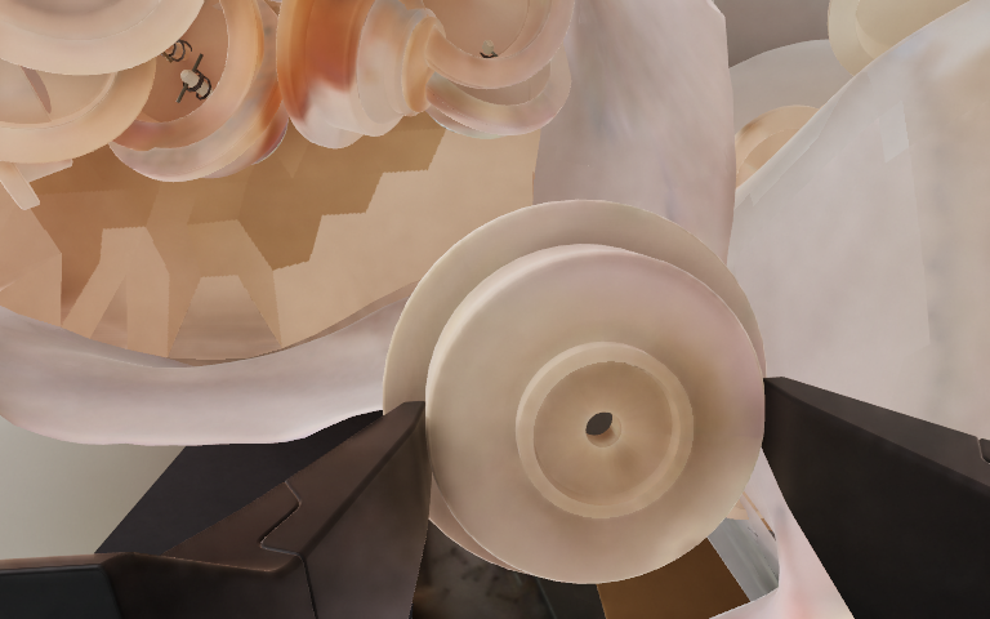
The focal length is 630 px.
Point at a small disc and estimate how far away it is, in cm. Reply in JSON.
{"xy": [471, 348], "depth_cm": 9.7}
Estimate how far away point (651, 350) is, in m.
0.099
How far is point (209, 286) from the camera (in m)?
0.321
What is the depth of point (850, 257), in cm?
25.4
